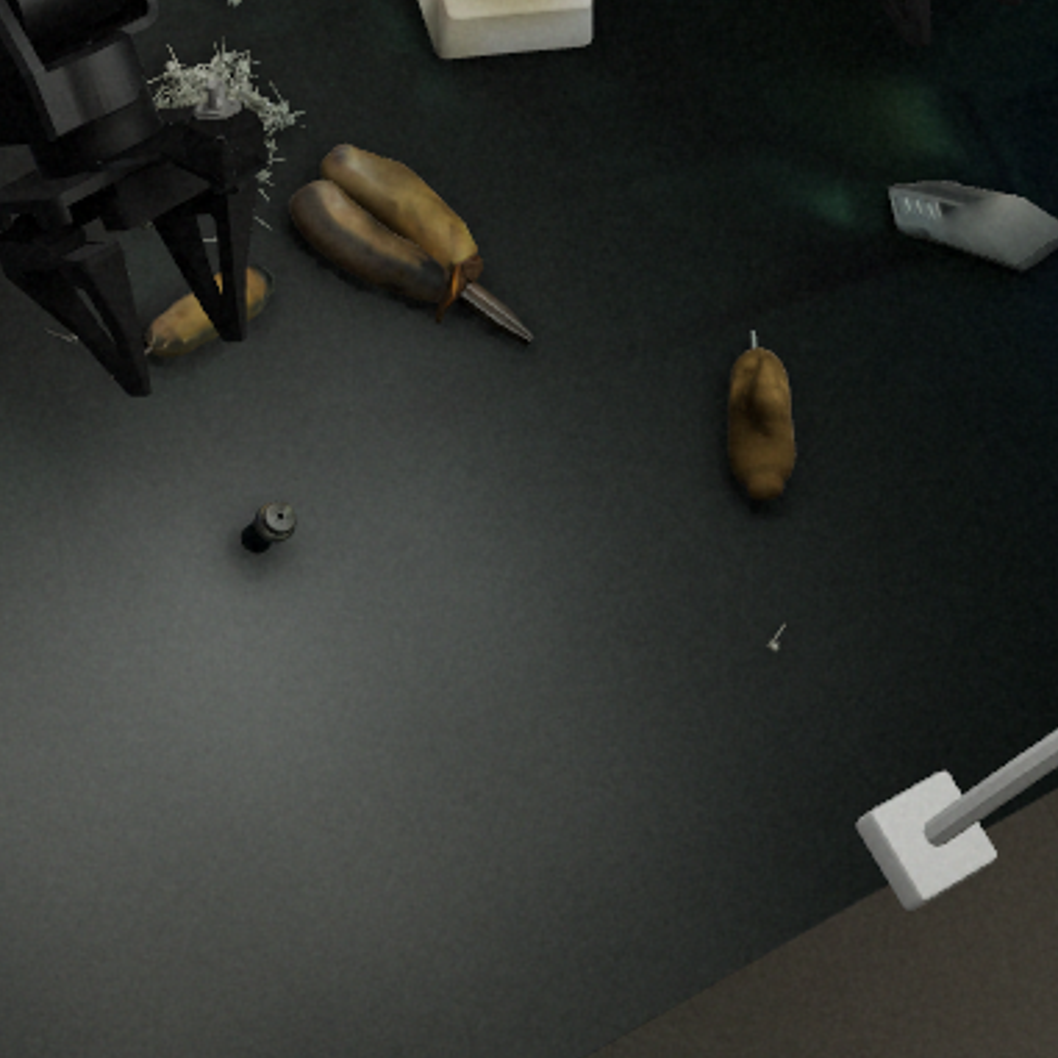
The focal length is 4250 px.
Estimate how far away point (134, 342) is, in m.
1.800
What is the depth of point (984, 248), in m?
2.151
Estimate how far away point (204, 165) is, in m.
1.739
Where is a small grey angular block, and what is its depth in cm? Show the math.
Position in the image: (1023, 245)
Opposite edges: (968, 252), (987, 191)
Size in the image = √((987 - 968)² + (252 - 191)²) = 64 px
Actual size ≈ 3.3 cm
Depth = focal length × actual size / size in the image = 4250 × 3.3 / 64 = 219.1 cm
